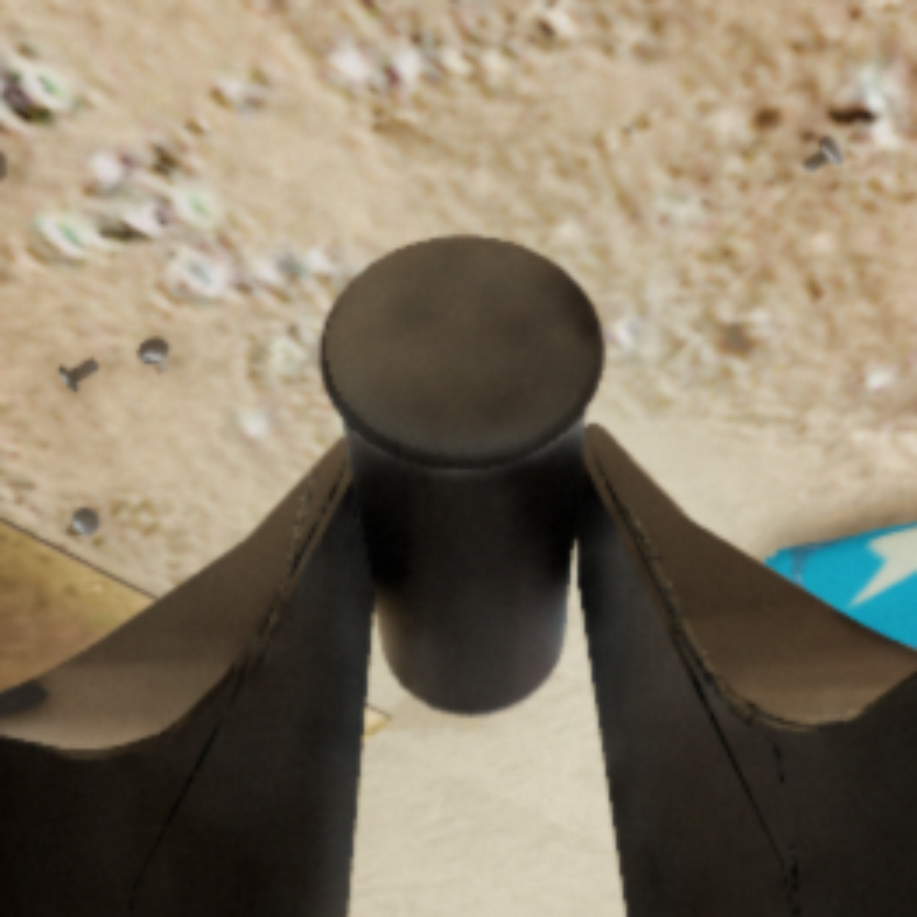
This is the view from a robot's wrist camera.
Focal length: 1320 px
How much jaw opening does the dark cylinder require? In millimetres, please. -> About 22 mm
